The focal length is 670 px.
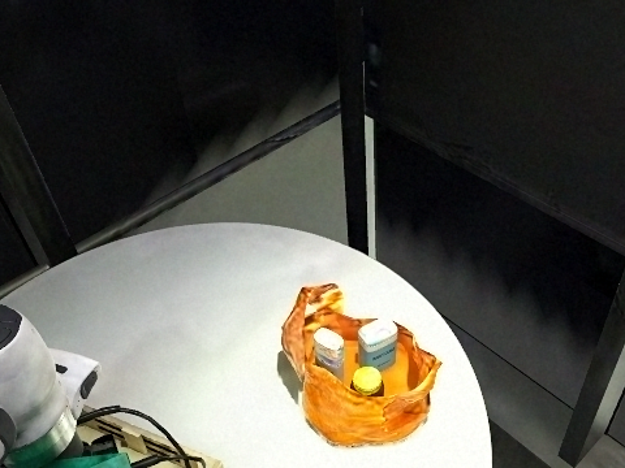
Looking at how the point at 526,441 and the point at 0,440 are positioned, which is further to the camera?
the point at 526,441

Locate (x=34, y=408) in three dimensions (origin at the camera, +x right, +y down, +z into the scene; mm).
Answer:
(-250, 158, 620)

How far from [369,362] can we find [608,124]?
2.205ft

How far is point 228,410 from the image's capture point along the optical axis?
41.25 inches

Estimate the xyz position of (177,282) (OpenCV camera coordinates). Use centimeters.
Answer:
(-24.7, 9.0, 125.2)

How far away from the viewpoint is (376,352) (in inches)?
40.71

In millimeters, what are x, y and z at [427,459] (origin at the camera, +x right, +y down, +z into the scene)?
(167, 328, 968)

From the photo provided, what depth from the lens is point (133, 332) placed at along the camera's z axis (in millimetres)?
1172

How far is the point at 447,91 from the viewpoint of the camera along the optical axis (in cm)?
156.5

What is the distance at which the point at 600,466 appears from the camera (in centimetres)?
200.5

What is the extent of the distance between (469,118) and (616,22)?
1.468 feet

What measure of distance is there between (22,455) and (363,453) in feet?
1.621

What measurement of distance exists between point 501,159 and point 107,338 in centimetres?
94.1

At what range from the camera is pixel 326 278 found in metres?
1.240

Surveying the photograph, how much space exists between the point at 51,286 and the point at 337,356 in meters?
0.588

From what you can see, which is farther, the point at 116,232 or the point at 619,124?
the point at 116,232

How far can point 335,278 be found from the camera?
1239 millimetres

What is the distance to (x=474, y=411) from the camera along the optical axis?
3.348ft

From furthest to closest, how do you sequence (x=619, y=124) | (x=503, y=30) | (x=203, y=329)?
(x=503, y=30), (x=619, y=124), (x=203, y=329)

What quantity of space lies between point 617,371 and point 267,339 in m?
1.035

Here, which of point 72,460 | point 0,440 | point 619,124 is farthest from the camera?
point 619,124

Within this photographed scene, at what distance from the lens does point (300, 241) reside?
1.317 meters

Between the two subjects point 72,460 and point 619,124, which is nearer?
point 72,460
